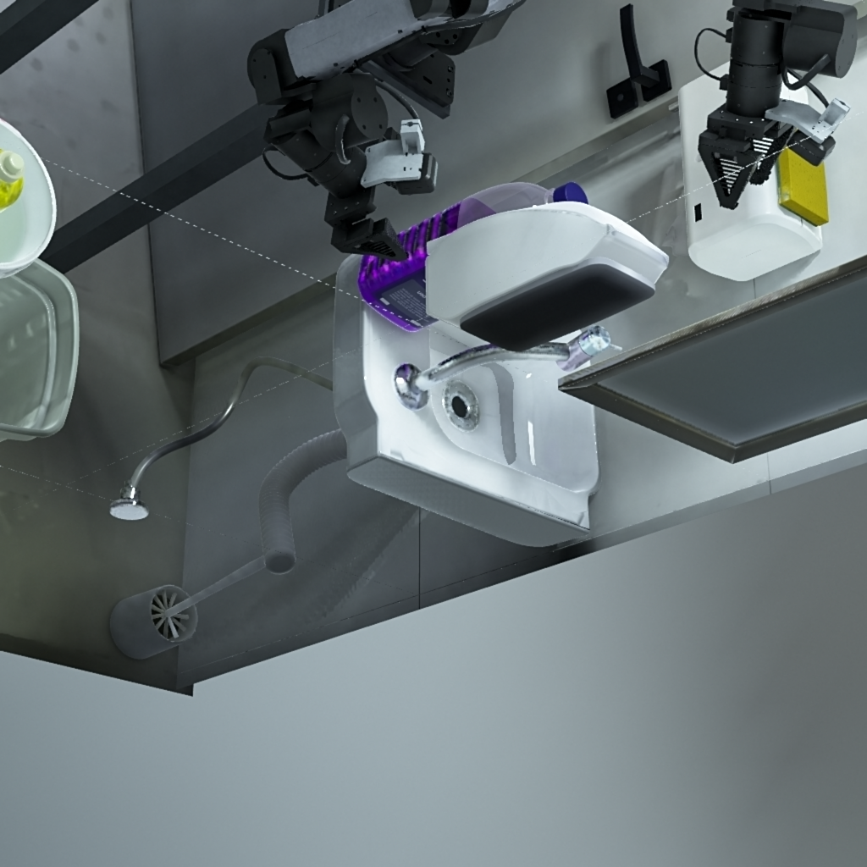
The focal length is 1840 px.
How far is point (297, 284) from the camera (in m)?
2.875
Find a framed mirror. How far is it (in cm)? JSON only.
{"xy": [792, 337], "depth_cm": 184.8}
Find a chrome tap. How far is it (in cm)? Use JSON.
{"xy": [571, 352], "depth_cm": 212.8}
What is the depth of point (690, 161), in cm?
226.8
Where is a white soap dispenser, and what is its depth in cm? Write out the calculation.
Location: (631, 272)
Opposite edges: (519, 209), (566, 334)
Span in the image = √((566 − 519)² + (334 − 209)²) = 134 px
Physical span ≈ 13.7 cm
Distance from the camera = focal length × physical span / span in the image = 1840 × 13.7 / 134 = 188.1 cm
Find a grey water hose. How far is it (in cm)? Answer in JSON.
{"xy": [128, 494], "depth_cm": 225.7}
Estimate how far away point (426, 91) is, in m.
2.229
